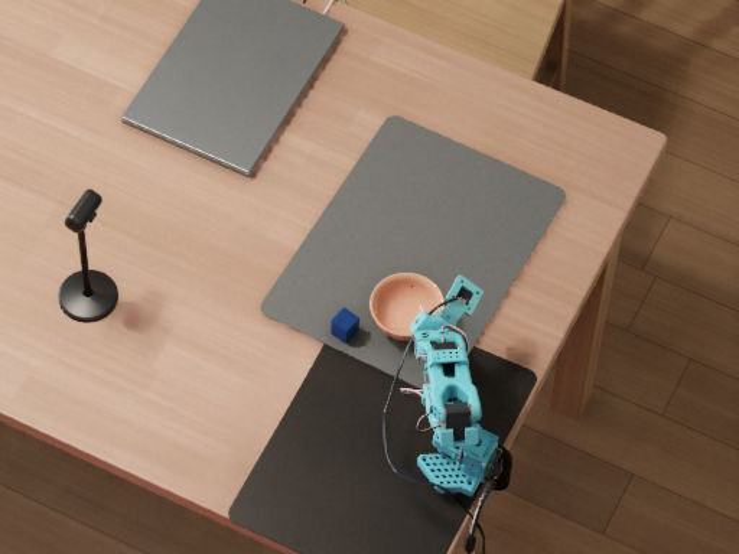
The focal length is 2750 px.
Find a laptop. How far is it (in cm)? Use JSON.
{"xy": [220, 121], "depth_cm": 400.7}
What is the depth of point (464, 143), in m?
4.018
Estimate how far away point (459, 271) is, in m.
3.897
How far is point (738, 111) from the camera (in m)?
4.980
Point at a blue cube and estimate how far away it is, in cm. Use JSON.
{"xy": [344, 323], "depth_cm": 380.2}
